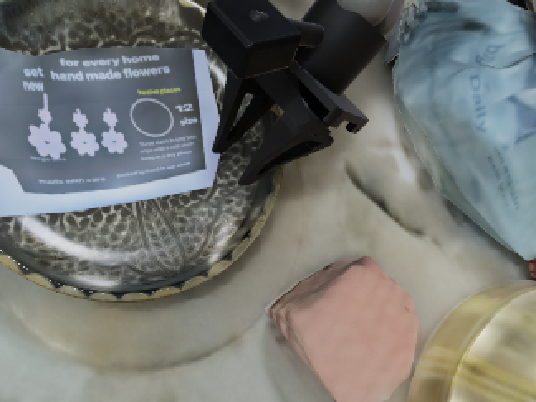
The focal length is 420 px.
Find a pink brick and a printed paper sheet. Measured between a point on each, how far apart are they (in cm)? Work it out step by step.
Pink brick: at (348, 308), depth ≈ 37.1 cm
Printed paper sheet: at (138, 126), depth ≈ 37.9 cm
Difference across the image ≈ 24.9 cm
Depth difference = 37.9 − 37.1 = 0.8 cm
Total distance = √(difference across the image² + depth difference²) = √(24.9² + 0.8²) = 24.9 cm
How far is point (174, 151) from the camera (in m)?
0.383
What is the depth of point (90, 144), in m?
0.364
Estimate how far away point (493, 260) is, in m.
0.477
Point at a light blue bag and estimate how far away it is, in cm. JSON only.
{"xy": [508, 110], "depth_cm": 40.1}
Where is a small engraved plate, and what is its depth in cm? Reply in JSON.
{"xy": [136, 248], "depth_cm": 35.9}
